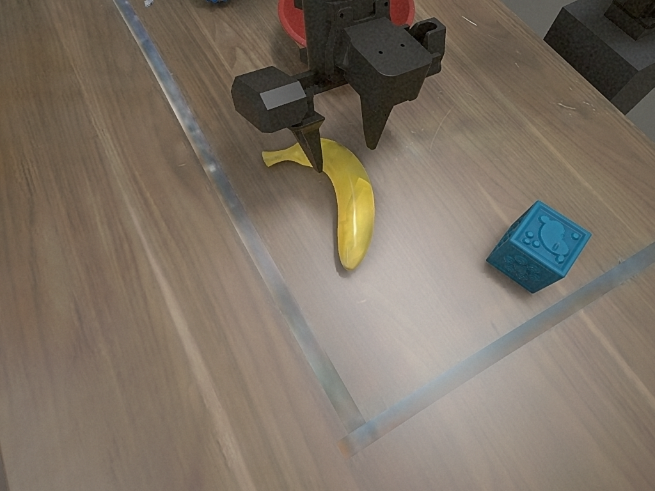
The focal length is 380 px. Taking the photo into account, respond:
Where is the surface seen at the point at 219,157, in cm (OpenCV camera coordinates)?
(-12.4, -10.1, 43.3)

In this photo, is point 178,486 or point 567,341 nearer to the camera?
point 178,486

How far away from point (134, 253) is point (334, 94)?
0.297 metres

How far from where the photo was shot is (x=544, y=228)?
0.338 m

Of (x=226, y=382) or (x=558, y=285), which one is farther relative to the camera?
(x=558, y=285)

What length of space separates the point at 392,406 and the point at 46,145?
47.6 centimetres

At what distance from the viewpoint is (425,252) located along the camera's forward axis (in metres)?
0.389

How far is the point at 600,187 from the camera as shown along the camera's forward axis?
0.419m

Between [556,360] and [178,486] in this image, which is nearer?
[178,486]

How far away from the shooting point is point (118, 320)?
1.186 ft

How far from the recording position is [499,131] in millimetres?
448

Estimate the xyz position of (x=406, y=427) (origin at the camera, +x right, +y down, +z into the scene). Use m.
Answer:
(0.068, 0.158, 0.327)

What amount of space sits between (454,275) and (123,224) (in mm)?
349

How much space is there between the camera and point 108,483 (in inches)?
12.22

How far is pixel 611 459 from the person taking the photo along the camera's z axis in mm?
318

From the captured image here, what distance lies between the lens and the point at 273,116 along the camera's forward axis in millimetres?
279

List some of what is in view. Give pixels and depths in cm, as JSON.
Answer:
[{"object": "blue block", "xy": [542, 253], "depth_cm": 33.1}, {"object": "yellow banana", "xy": [358, 234], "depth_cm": 36.1}]

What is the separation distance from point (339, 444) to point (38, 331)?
0.984 feet
